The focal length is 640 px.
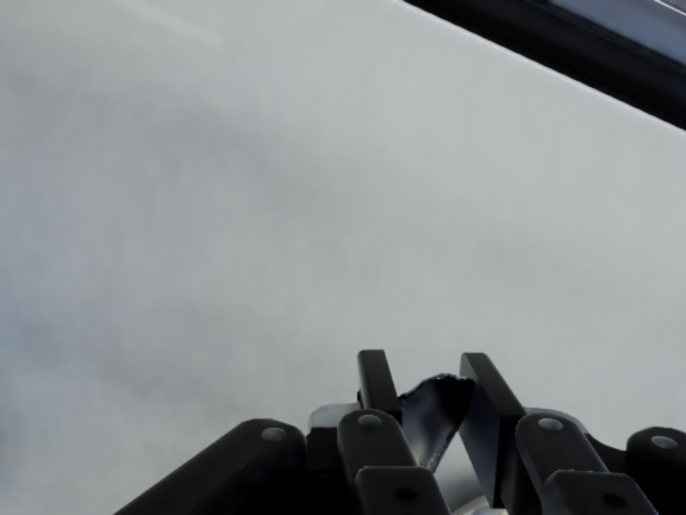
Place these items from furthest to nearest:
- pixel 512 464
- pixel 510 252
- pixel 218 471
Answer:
pixel 510 252 > pixel 512 464 > pixel 218 471

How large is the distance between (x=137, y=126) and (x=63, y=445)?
166 millimetres

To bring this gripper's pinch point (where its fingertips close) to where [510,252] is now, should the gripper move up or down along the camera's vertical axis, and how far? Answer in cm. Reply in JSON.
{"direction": "up", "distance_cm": 3.6}

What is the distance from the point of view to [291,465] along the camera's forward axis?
0.363ft

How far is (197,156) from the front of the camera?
0.829ft

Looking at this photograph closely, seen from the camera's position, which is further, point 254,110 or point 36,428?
point 36,428

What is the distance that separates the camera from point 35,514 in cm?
32.7

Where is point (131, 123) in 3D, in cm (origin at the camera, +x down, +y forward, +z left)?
(-5.2, 24.6, 8.2)

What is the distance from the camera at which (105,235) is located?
265mm

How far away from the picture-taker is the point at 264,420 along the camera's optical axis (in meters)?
0.120

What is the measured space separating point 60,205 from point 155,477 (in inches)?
5.78

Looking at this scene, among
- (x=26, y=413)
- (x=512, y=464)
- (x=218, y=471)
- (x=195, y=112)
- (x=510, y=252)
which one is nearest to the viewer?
(x=218, y=471)

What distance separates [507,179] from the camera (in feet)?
0.858

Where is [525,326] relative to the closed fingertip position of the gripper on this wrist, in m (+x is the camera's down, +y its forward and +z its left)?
(-0.004, 0.120, -0.061)

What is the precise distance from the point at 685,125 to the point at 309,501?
0.278 metres

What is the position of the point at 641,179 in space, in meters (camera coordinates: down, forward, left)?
(-0.031, 0.264, -0.118)

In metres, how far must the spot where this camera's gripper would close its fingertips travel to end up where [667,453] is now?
0.065

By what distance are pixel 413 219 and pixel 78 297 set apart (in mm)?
149

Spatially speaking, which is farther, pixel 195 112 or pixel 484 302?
pixel 484 302

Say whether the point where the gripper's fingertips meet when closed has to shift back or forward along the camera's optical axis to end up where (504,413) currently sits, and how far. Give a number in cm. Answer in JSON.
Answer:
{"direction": "back", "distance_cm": 3.6}

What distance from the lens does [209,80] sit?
0.241 m

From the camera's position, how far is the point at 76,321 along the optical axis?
28.1cm

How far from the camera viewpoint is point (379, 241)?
27.0 centimetres

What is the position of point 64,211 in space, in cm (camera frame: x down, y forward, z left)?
(-1.9, 26.0, 11.5)

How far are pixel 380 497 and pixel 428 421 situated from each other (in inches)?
2.55

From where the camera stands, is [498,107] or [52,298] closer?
[498,107]
